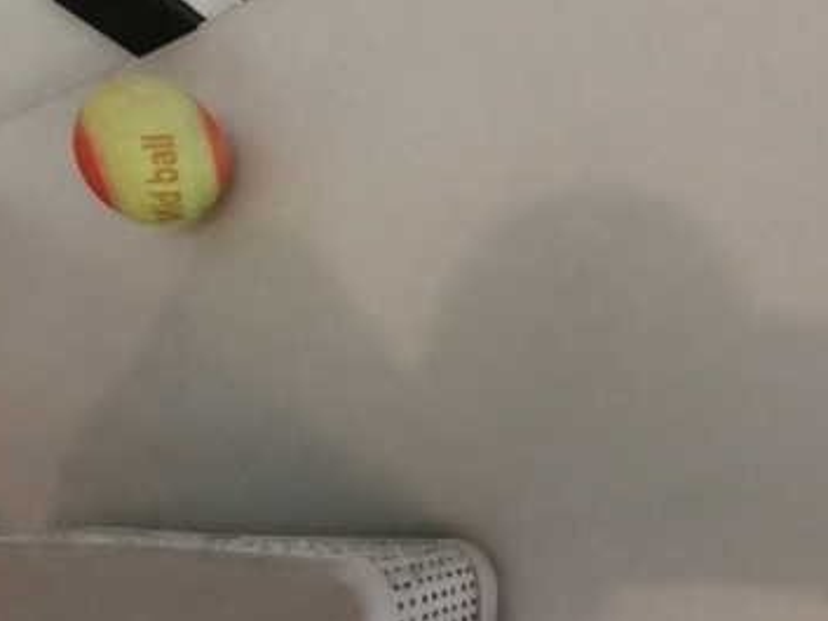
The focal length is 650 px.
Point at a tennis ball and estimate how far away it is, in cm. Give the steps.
Position in the image: (163, 158)
Opposite edges: (101, 200), (199, 102)
Size in the image = √((199 − 101)² + (200 − 102)²) = 139 px
Physical size ≈ 6.3 cm
Depth = focal length × physical size / size in the image = 650 × 6.3 / 139 = 29.5 cm
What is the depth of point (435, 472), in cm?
24.5
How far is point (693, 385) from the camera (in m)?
0.203
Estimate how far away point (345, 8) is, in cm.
30.6
